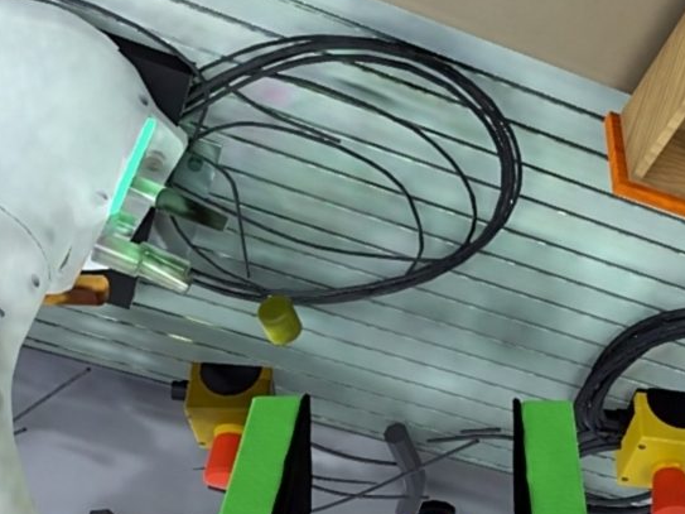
### Give the depth of pixel (x=517, y=222) relative to the camera.
[A] 66.3 centimetres
[B] 127.3 centimetres
[C] 18.0 centimetres
[D] 34.5 centimetres
A

### Which sits closer to the camera, pixel (x=46, y=422) or pixel (x=529, y=462), in this frame?
[A] pixel (x=46, y=422)
[B] pixel (x=529, y=462)
B

### How far apart are pixel (x=517, y=222) and pixel (x=589, y=445) in real space, point to point?
[A] 14.9 centimetres
[B] 27.1 centimetres
B

